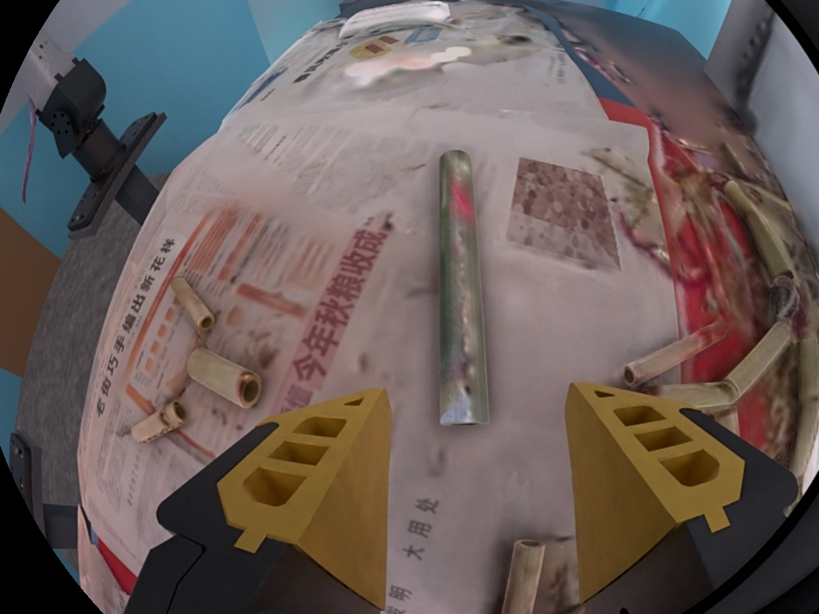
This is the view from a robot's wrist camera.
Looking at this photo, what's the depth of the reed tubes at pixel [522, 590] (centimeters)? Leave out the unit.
10.0
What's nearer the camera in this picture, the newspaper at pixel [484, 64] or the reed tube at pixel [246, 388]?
reed tube
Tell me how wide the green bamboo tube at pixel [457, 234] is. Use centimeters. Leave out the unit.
2.1
